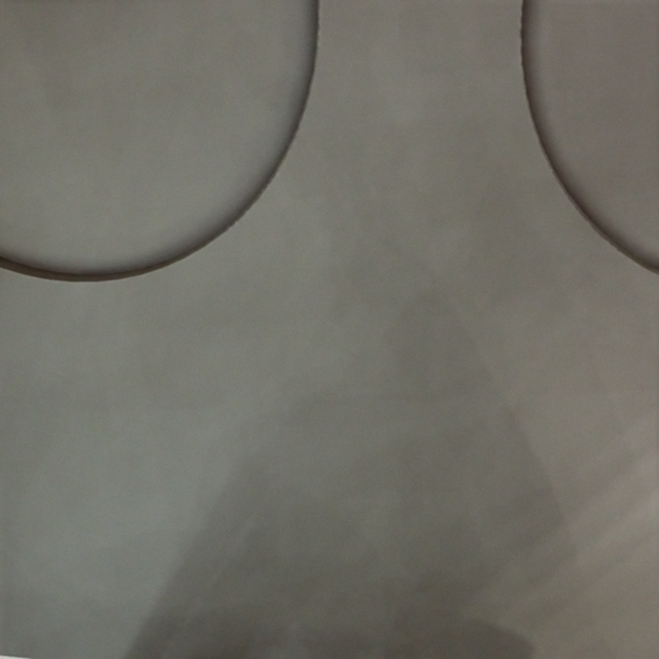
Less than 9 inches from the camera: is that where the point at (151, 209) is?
yes

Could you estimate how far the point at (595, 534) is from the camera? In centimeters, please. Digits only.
12

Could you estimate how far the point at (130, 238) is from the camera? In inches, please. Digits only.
4

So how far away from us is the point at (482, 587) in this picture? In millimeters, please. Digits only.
125

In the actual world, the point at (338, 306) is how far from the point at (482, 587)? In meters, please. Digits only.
0.06

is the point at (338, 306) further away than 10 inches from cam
no

